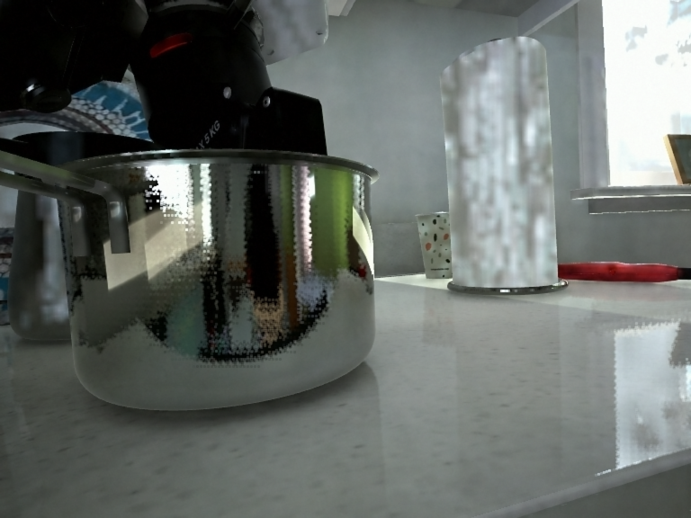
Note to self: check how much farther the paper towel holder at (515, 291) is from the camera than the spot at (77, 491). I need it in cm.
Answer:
33
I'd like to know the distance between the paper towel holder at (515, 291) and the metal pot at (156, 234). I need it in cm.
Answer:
39
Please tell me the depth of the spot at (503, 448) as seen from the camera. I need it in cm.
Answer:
13
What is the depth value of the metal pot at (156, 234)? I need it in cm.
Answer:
15
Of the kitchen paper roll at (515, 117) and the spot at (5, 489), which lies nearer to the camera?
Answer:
spot at (5, 489)
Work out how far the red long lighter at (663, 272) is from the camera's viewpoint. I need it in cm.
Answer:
48
